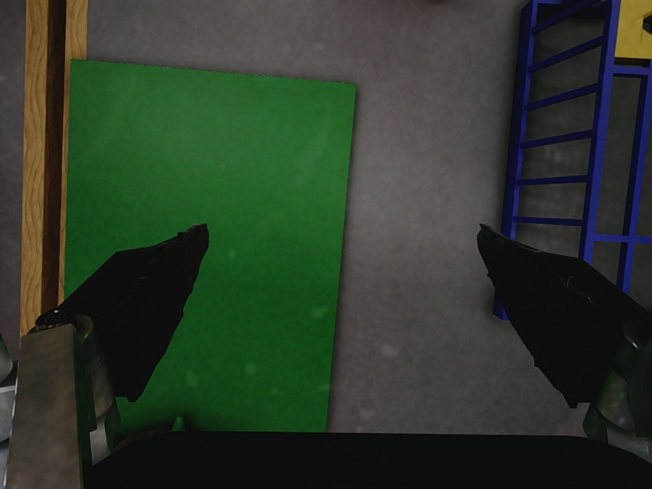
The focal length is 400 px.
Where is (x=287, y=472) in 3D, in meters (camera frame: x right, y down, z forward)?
(-0.004, 0.024, 0.043)

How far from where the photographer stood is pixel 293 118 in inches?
8.94

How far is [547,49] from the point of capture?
8.94 inches

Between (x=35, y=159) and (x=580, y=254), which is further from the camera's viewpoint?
(x=35, y=159)

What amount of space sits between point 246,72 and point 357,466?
225 mm

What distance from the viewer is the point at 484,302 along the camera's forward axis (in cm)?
24.0

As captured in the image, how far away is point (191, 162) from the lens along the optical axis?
0.752ft

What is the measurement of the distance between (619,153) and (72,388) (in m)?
0.281

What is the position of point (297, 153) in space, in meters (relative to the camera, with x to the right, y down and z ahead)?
(-0.016, -0.052, 0.229)

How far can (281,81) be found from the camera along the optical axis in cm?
22.5

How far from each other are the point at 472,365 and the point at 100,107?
26.3 cm

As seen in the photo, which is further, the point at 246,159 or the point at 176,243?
the point at 246,159

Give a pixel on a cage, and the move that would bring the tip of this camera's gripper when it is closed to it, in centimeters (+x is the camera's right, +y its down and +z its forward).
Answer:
(629, 42), offset (12.2, -7.9, 3.7)

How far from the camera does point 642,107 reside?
0.573 feet

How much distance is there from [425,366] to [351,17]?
207 mm

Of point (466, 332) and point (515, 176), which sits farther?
point (466, 332)

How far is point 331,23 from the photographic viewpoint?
226 millimetres

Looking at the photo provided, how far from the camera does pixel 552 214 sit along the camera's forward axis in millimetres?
235
